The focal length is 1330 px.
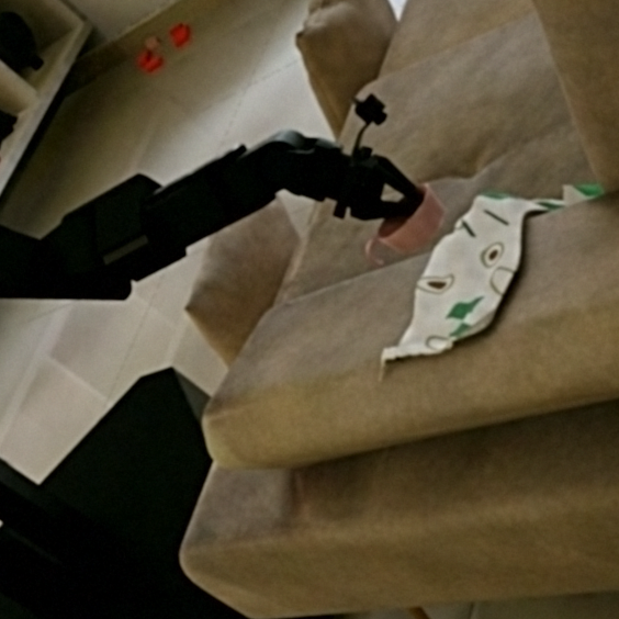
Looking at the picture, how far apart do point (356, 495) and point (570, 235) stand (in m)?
0.402

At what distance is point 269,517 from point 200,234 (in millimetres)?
356

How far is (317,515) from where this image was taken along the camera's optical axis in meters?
1.477

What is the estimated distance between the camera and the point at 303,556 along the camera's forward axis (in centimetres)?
150.6

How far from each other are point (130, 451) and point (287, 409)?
861 mm

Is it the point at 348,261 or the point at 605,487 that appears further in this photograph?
the point at 348,261

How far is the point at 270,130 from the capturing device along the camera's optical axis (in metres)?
3.185

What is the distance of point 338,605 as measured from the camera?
1.591 meters

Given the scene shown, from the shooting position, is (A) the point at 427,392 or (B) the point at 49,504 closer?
(A) the point at 427,392

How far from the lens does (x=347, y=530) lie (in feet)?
4.708

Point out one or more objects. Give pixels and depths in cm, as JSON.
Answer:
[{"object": "pink container", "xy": [396, 233], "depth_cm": 151.2}]

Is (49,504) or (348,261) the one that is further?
(49,504)

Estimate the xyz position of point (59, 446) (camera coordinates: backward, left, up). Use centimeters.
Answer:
(-294.8, 55.6, -30.4)

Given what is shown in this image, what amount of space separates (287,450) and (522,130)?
1.809ft

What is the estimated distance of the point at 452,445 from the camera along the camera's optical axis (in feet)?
4.564

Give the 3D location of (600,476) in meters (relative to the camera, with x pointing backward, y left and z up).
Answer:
(-1.218, -0.265, -0.152)

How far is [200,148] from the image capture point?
11.253 ft

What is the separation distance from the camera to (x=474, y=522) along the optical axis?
51.86 inches
